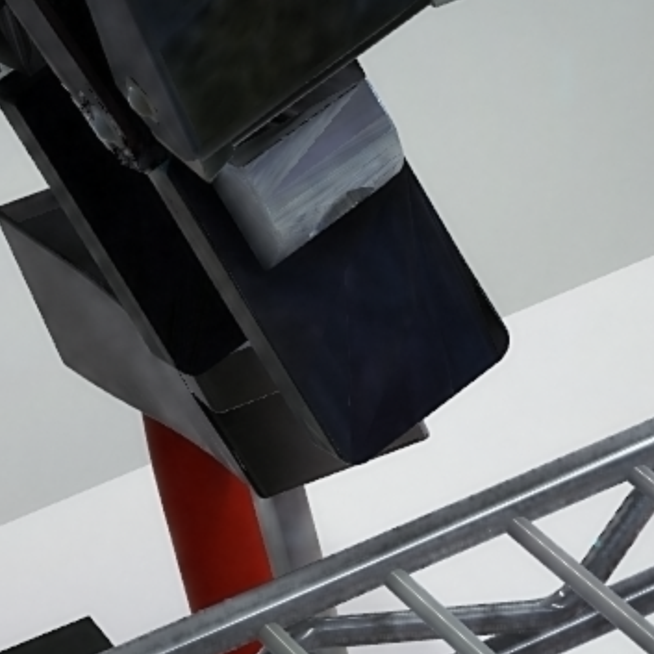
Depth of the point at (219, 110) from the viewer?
39.5 cm

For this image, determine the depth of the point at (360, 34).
40.1 cm

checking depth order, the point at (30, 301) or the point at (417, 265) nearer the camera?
The point at (417, 265)

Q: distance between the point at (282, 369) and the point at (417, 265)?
1.7 cm

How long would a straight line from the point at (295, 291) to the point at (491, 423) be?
163.7 cm

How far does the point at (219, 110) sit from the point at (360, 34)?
1.5 cm

